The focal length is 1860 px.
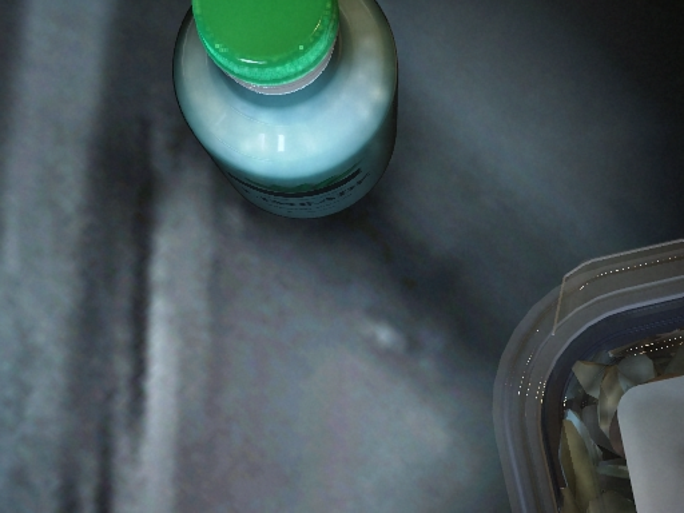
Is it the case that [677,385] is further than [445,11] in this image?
No

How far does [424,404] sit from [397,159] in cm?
6.4

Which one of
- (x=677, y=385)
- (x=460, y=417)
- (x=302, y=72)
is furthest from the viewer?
(x=460, y=417)

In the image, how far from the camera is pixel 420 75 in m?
0.49

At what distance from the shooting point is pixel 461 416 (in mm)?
481

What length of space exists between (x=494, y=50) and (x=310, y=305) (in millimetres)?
83

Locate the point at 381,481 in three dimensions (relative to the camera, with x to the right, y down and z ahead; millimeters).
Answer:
(10, 58, 480)

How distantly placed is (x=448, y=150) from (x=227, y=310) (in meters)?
0.07

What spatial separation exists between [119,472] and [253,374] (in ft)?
0.14

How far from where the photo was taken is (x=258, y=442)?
1.580 ft

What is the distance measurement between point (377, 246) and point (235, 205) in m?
0.04

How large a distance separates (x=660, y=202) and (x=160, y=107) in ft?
0.44

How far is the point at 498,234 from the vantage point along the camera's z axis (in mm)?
484

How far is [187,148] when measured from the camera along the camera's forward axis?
488 millimetres

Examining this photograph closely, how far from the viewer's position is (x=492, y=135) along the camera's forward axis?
0.49 m

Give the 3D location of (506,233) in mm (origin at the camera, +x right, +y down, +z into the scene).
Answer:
(43, -6, 484)

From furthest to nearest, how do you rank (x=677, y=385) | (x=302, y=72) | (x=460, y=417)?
(x=460, y=417) > (x=677, y=385) > (x=302, y=72)

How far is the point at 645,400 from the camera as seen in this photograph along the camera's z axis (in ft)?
1.36

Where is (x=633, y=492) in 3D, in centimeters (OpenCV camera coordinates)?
(6.5, 5.2, 41.3)

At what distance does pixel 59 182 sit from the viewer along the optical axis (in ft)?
1.60

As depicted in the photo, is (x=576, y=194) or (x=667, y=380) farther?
(x=576, y=194)

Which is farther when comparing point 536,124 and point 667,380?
point 536,124

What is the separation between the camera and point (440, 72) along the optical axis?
1.600 ft
